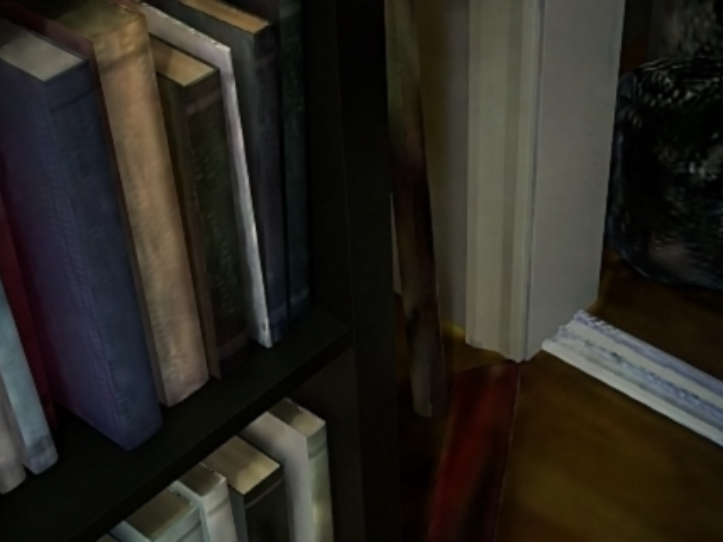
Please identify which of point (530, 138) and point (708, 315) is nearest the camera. point (530, 138)
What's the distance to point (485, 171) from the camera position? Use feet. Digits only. 4.0
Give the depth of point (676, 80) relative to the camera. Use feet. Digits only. 4.3
